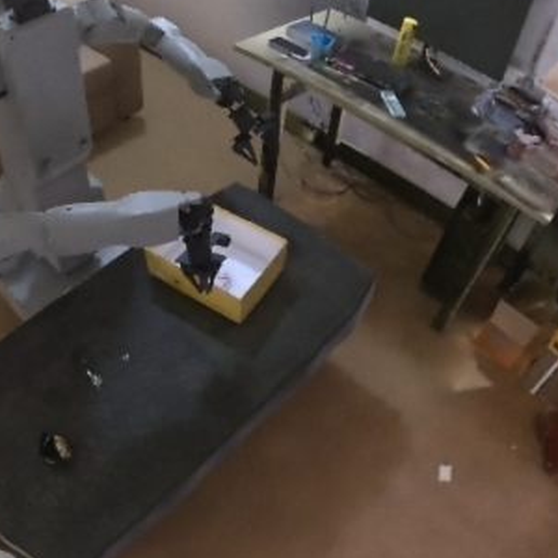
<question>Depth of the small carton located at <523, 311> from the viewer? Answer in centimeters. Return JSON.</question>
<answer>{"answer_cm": 178}</answer>
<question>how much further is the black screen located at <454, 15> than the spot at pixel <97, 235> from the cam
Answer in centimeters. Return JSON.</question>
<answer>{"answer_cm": 54}</answer>
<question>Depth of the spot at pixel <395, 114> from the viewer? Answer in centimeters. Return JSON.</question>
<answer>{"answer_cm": 158}</answer>
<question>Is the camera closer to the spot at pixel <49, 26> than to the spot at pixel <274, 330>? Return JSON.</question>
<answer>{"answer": true}</answer>
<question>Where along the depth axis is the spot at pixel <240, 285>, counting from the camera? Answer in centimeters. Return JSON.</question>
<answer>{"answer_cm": 151}</answer>
